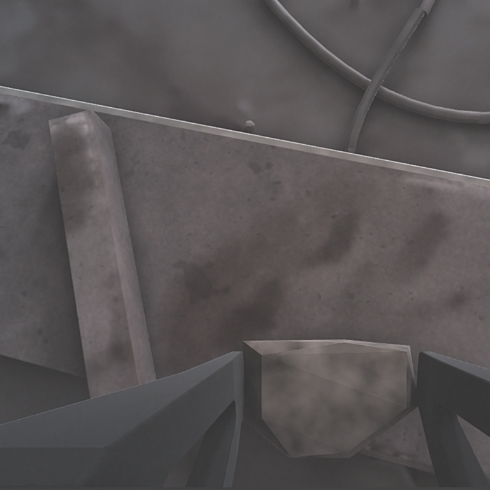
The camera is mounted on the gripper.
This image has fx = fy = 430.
You point straight at the short rectangular block at (95, 211) after moving 0.078 metres left and 0.038 metres up.
The grey cord at (377, 83) lies ahead of the gripper tips, along the gripper axis, by 0.093 metres.
The gripper is lined up with the grey cord at (377, 83) once it moves 0.024 metres right and 0.084 metres up.
